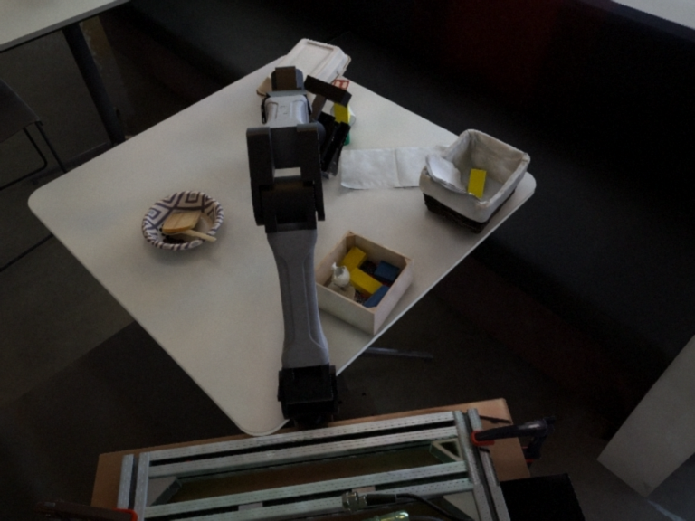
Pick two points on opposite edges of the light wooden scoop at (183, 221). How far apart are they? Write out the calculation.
True size ≈ 6.6 cm
Opposite edges: (163, 223), (198, 220)
Apparent size = √((198 − 163)² + (223 − 220)²) = 35 px
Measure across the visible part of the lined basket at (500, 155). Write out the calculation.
True size ≈ 18.9 cm
Opposite edges: (449, 220), (491, 136)
Apparent size = √((491 − 449)² + (220 − 136)²) = 94 px
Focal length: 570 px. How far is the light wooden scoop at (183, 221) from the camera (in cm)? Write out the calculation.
Depth = focal length × true size ÷ apparent size = 570 × 6.6 ÷ 35 = 107.5 cm
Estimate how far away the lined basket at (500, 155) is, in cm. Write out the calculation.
Depth = focal length × true size ÷ apparent size = 570 × 18.9 ÷ 94 = 114.6 cm
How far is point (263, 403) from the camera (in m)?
0.867
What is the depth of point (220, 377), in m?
0.898
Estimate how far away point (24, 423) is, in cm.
115.9
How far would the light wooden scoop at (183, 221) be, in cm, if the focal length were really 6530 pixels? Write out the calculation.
Depth = focal length × true size ÷ apparent size = 6530 × 6.6 ÷ 35 = 1231.4 cm
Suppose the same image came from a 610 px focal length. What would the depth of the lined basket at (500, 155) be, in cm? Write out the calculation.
Depth = focal length × true size ÷ apparent size = 610 × 18.9 ÷ 94 = 122.6 cm
